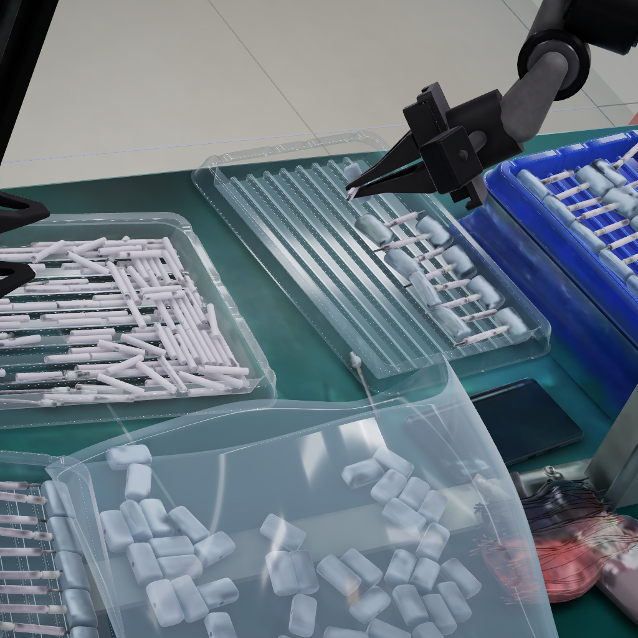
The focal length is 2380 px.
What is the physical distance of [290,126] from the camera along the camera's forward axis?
3.606m

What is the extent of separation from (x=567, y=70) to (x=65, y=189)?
0.451m

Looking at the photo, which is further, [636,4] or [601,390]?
[601,390]

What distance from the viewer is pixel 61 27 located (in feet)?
11.754

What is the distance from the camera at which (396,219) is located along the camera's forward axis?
216.6 centimetres

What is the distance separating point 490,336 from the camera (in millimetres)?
2094

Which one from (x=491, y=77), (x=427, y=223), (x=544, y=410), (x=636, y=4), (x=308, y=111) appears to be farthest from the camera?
(x=491, y=77)

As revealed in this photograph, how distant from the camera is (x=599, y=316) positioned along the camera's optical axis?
2.088m

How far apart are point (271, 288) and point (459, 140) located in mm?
266

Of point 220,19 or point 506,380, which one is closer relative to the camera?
point 506,380

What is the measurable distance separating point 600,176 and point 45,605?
0.784m

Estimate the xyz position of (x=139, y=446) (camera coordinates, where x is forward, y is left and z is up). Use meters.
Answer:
(1.821, 0.137, -0.097)

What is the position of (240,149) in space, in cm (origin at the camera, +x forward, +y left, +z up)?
(351.3, 11.5, 25.0)

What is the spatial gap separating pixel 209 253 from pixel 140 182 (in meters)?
0.097

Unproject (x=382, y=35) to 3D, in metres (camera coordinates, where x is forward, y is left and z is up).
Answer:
(3.898, -0.105, 0.465)

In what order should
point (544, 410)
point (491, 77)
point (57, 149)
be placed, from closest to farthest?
point (544, 410) < point (57, 149) < point (491, 77)

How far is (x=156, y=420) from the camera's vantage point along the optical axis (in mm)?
1871

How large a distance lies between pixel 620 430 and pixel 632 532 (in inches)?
3.39

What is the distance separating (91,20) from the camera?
3625 millimetres

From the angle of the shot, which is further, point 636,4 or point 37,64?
point 37,64

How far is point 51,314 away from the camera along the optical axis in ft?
6.258

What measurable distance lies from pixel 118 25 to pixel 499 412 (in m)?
1.763

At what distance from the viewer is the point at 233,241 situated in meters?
2.078
